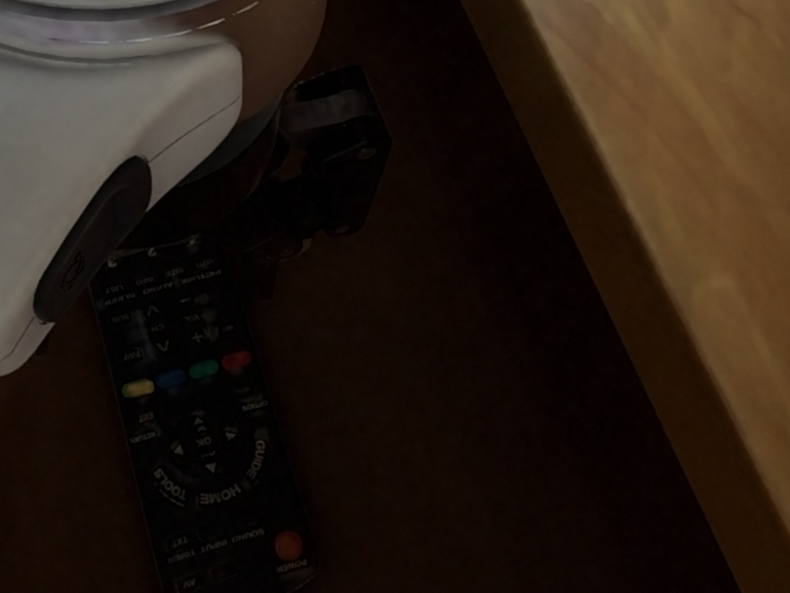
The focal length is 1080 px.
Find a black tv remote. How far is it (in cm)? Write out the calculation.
Pixel: (246, 546)
Edges: (128, 449), (272, 407)
Span in pixels = √((272 − 128)² + (449 − 407)²) = 150 px
True span ≈ 4.9 cm
Depth = focal length × true span / span in pixels = 1080 × 4.9 / 150 = 35.3 cm
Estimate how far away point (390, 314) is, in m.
0.40
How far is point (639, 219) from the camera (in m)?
0.18
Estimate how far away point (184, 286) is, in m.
0.38
